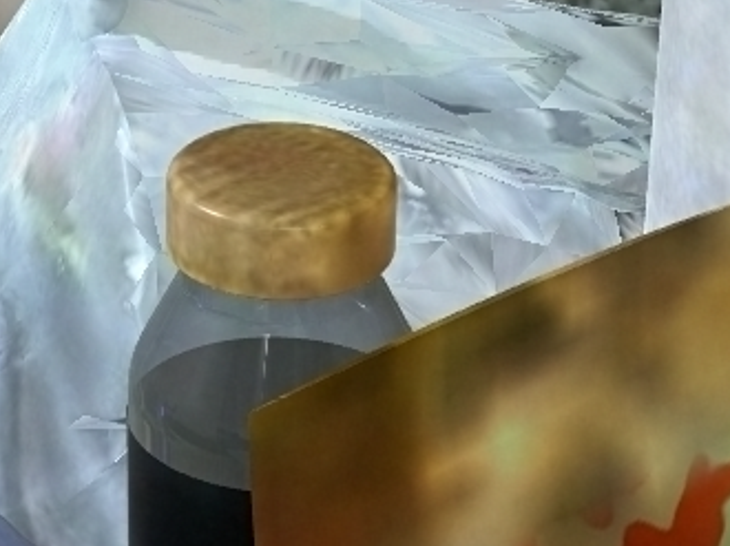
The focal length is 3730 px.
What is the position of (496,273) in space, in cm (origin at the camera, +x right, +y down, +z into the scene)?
(3.5, 0.0, 100.4)

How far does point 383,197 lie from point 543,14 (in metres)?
0.289

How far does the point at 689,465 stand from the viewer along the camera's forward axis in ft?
2.881

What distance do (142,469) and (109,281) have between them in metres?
0.097

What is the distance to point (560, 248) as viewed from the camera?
3.364ft

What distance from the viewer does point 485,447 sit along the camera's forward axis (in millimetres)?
834

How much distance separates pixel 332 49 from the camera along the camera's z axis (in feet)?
3.350

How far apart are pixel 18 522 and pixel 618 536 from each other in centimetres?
17.4

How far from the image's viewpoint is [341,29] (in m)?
1.033

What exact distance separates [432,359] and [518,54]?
274 mm

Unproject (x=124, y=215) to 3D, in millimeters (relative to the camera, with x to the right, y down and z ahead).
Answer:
(-60, -14, 938)

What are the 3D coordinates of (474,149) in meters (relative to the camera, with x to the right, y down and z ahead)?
(0.030, -0.034, 1.024)

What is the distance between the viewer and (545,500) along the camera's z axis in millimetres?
847

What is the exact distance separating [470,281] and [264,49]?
0.275ft

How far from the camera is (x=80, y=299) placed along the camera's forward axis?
944mm

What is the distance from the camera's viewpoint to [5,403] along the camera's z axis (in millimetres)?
959

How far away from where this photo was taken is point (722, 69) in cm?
90.4

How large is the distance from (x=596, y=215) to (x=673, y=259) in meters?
0.180
